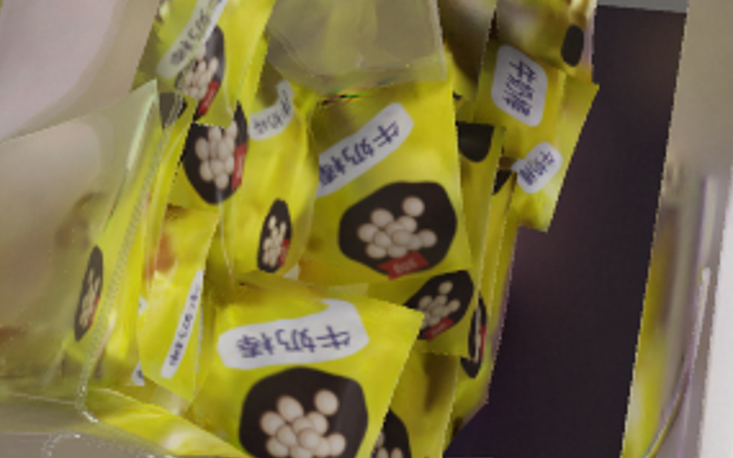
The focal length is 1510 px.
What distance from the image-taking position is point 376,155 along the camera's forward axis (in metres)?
0.661

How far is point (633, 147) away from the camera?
1.112m

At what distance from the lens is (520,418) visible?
999mm

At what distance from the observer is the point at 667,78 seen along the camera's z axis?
1.145 metres

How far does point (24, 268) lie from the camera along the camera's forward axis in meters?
0.489

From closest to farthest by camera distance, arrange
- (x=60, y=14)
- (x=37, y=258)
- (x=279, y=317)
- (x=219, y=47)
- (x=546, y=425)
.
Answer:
(x=37, y=258) < (x=60, y=14) < (x=219, y=47) < (x=279, y=317) < (x=546, y=425)

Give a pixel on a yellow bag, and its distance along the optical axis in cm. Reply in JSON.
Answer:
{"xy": [376, 163], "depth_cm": 66.0}

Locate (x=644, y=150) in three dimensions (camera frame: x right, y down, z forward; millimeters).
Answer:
(206, -58, 1110)

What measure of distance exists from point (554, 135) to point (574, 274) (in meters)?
0.288

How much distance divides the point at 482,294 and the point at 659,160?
1.357 feet

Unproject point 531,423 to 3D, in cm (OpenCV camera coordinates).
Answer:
(10.9, 12.9, 99.6)

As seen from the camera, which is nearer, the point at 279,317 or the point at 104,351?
the point at 104,351

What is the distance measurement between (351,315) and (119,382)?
14.0cm

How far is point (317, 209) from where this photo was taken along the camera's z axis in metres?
0.667

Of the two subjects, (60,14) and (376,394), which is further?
(376,394)

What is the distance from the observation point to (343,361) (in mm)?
600

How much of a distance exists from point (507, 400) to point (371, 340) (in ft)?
1.357

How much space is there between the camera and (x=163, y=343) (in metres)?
0.564
